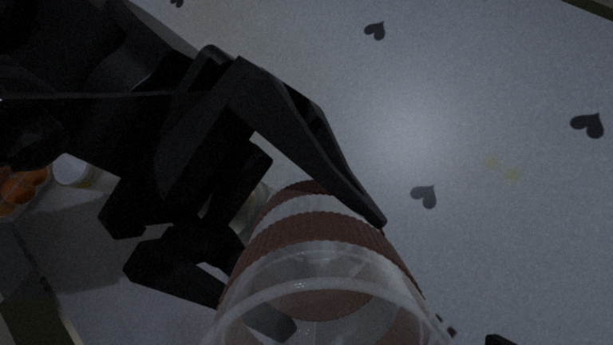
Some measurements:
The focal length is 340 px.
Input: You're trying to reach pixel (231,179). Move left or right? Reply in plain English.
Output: Left, that's it.
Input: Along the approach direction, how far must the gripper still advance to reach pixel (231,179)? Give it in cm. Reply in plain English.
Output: Around 10.5 centimetres forward.
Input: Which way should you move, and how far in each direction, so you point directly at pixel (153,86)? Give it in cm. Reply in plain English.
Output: Translate 7.3 centimetres to the left and 7.3 centimetres up.
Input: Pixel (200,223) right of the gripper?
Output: No.
